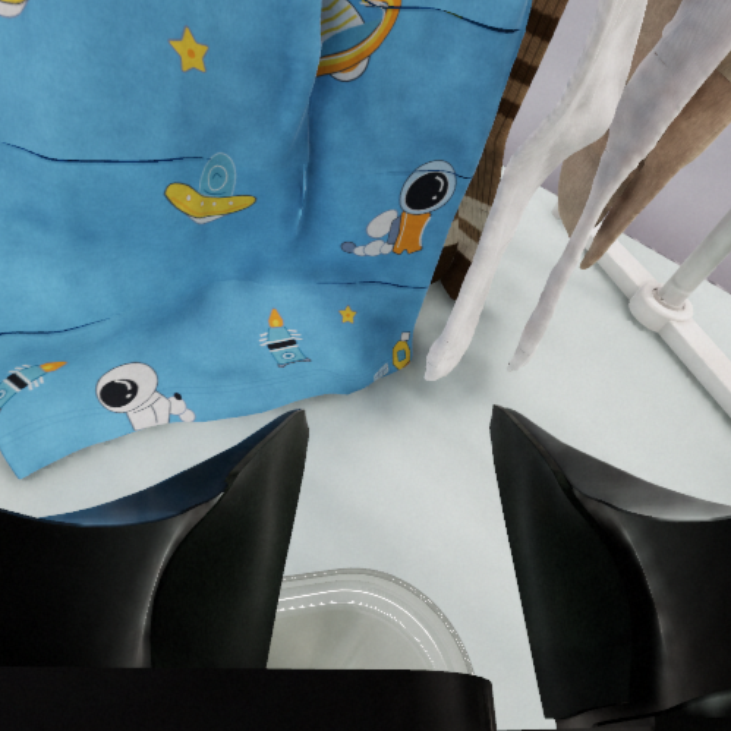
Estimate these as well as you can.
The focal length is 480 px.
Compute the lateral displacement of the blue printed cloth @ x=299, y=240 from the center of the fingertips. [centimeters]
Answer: 6 cm to the left
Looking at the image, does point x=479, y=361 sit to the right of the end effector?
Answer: yep
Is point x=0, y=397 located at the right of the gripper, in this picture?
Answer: nope
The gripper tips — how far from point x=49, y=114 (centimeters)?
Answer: 16 cm
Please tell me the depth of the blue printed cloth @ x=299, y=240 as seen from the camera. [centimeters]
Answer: 29 cm
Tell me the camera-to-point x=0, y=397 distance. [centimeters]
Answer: 24 cm
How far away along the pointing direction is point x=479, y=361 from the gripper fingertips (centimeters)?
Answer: 18 cm
